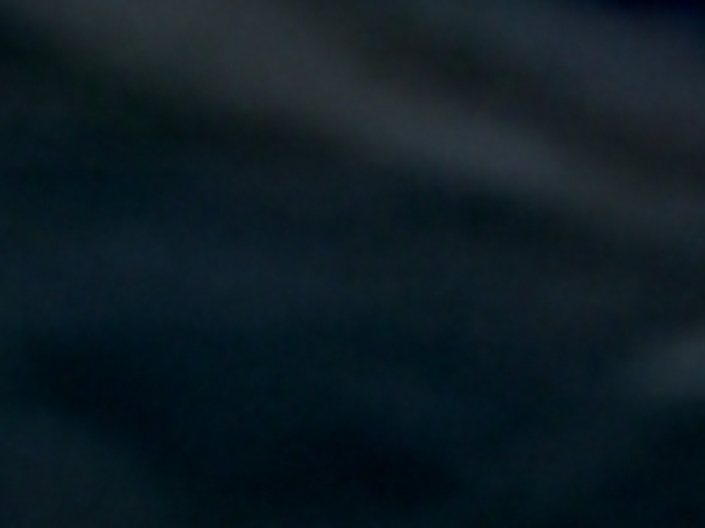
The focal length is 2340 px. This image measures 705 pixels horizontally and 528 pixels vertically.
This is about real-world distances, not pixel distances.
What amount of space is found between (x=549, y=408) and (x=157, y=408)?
1.2cm

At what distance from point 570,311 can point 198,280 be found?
0.41 inches

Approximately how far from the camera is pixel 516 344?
0.066m

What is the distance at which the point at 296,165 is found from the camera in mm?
63

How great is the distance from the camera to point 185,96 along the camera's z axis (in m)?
0.062

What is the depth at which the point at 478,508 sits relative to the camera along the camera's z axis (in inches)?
2.81

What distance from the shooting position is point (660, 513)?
70 mm

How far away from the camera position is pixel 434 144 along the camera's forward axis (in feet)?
0.204

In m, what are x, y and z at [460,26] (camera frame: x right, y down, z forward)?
(0.003, -0.006, 0.060)

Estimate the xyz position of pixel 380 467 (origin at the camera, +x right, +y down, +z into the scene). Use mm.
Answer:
(1, 6, 71)

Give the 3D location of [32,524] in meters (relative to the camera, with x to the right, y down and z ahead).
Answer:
(-0.010, 0.008, 0.073)

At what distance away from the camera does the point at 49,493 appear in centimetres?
7.2

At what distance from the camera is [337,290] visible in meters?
0.066

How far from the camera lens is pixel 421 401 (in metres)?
0.069
